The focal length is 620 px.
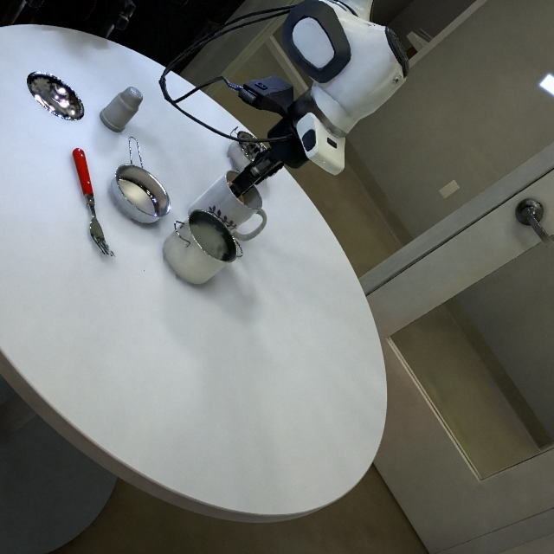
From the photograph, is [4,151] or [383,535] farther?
[383,535]

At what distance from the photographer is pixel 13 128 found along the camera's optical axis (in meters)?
0.835

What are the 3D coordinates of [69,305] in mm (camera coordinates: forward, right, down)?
(734, -247, 34)

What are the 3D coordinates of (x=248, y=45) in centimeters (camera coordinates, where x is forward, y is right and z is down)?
(239.1, -11.3, -90.0)

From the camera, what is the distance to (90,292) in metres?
0.770

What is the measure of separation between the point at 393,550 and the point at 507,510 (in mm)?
421

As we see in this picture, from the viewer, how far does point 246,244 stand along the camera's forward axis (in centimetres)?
110.9

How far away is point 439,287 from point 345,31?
1445mm

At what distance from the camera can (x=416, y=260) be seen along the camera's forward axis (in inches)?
85.83

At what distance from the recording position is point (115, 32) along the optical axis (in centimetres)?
216.7

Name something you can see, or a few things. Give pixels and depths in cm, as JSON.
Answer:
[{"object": "steel pot", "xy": [193, 250], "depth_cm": 88.4}, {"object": "steel lid", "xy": [55, 92], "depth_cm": 93.4}, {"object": "small steel pan", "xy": [143, 200], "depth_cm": 95.6}, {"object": "red handled fork", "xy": [88, 193], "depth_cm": 85.5}]

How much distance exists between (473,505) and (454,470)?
0.138 metres

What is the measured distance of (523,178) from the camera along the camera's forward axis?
1.963 m

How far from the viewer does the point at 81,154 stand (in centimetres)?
88.8

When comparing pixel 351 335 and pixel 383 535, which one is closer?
pixel 351 335

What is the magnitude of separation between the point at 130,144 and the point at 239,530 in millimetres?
1184

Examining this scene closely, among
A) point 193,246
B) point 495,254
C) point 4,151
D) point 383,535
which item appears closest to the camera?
point 4,151

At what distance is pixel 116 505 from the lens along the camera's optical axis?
4.862 ft
